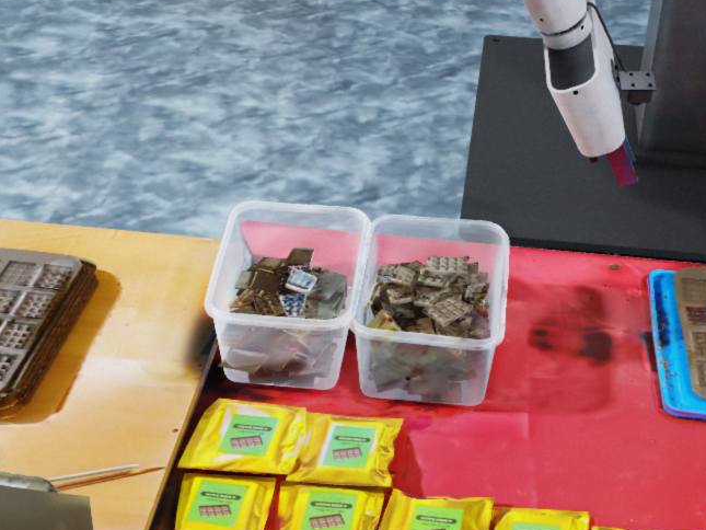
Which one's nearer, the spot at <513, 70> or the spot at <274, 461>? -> the spot at <274, 461>
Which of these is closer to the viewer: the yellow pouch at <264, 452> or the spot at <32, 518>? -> the spot at <32, 518>
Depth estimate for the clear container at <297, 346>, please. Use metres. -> 1.072 meters
